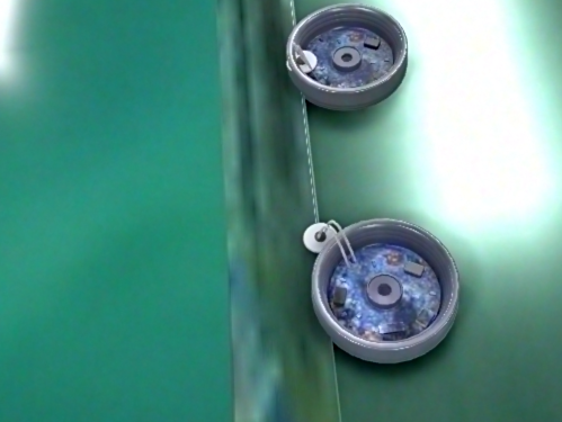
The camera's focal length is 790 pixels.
Estimate depth: point [401, 29]. Answer in a sentence.
That's 45.7 centimeters.

From the camera, how far is point [309, 3]? Answer in a sentence.
Point [309, 3] sits about 50.0 centimeters away.

dist point [150, 221] to point [309, 3]? Tell me briefly.
Close to 18.0 centimeters.

Estimate the distance from the camera to point [196, 348]. Tell me briefly.
Approximately 38.3 centimeters.

How far does the camera sit from point [16, 5]? Answer in a sentence.
The depth is 51.9 centimeters.

Check: point [150, 221] nearer than 30 centimeters to camera?
Nope

What's the camera's distance to point [106, 26]? Answer in a sentence.
I'd say 50.1 centimeters.

